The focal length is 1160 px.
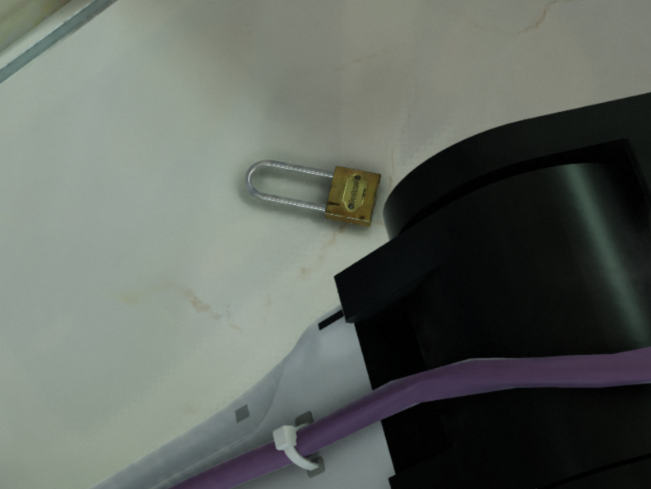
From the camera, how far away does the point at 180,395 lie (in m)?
0.598

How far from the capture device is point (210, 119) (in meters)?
0.669

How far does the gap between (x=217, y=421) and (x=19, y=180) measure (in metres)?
0.380

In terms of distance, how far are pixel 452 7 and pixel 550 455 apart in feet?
1.664

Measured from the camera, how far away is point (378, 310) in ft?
0.900

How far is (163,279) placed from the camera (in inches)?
24.65

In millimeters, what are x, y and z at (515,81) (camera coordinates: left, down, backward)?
(-112, -96, -681)

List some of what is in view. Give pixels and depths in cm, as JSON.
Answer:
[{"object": "brass padlock", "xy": [358, 193], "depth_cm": 63.3}]

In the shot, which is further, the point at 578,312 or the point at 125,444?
the point at 125,444

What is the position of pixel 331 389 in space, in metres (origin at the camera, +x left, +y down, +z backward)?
(-0.001, 0.035, -0.279)

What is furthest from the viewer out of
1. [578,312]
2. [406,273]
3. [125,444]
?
[125,444]

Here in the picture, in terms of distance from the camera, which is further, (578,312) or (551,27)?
(551,27)

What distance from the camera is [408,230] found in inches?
10.45

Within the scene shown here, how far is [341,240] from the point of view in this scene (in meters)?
0.636

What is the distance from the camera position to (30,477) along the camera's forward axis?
58.0 centimetres

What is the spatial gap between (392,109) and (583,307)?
442mm

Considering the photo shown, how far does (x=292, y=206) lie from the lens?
0.638m

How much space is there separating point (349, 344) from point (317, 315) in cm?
34.0
